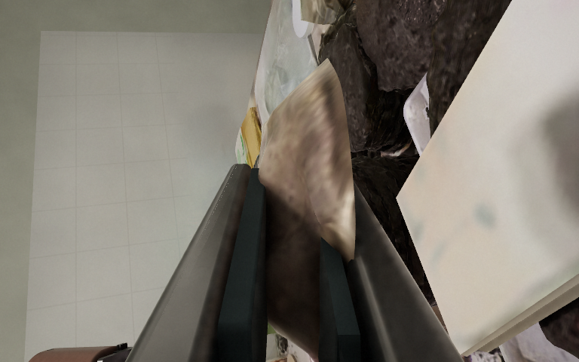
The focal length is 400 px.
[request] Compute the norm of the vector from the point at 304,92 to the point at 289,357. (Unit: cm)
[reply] 148.3
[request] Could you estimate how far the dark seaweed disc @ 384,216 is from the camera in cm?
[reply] 41.1
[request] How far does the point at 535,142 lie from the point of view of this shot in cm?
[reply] 11.8
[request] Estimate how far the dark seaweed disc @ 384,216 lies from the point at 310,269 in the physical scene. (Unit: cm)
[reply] 36.8
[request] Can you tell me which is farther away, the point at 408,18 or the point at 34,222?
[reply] point at 34,222
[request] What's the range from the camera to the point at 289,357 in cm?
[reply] 140.5
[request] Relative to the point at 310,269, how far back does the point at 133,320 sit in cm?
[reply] 149.8
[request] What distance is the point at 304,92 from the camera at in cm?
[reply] 6.4
